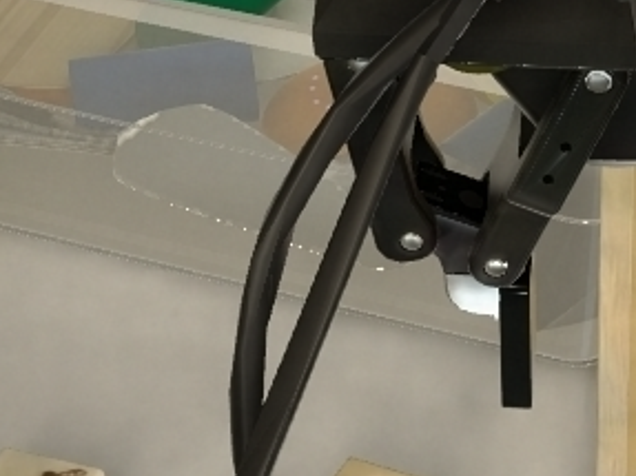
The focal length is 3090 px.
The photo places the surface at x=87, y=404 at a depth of 0.923 m.
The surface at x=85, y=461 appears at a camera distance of 0.901 m.
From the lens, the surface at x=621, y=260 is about 0.817 m away.
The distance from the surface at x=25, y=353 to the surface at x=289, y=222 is 0.452 m.
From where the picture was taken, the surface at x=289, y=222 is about 0.502 m away.
